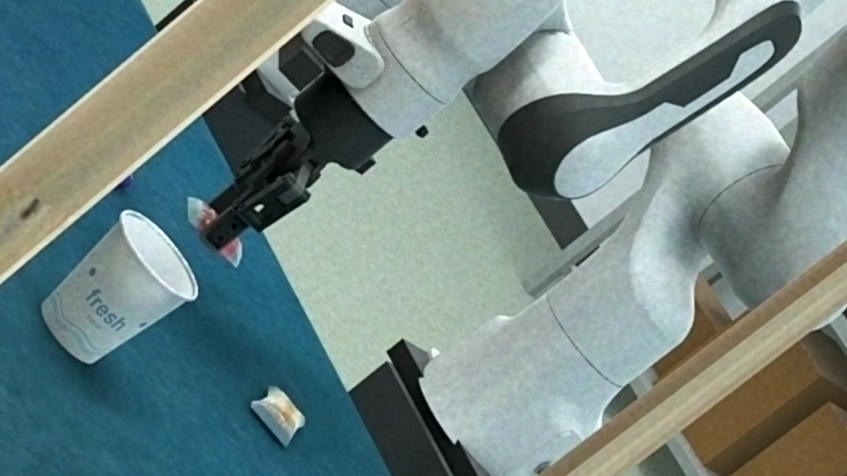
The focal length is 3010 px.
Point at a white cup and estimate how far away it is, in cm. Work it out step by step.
Pixel: (142, 295)
Edge pixels: (66, 348), (171, 242)
Size in pixels = √((171 − 66)² + (348 − 242)²) = 149 px
True size ≈ 11.4 cm
Distance from the camera = focal length × true size ÷ size in pixels = 3010 × 11.4 ÷ 149 = 230.3 cm
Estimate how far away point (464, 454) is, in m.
2.694
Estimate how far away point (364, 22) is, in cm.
235.7
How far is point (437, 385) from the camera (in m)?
2.727
